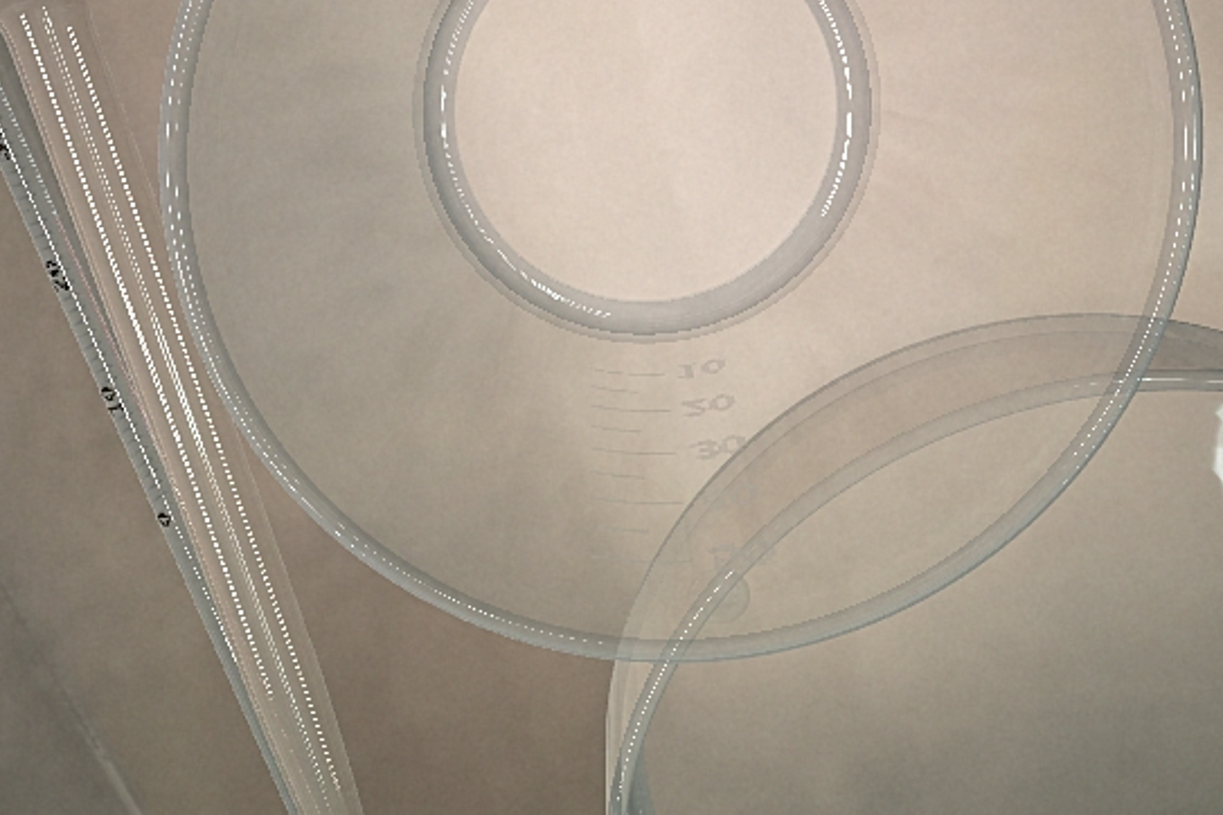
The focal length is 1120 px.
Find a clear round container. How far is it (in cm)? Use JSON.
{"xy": [467, 43], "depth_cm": 10.0}
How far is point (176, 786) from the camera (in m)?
0.120
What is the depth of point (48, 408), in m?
0.110
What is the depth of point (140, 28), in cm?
10.1
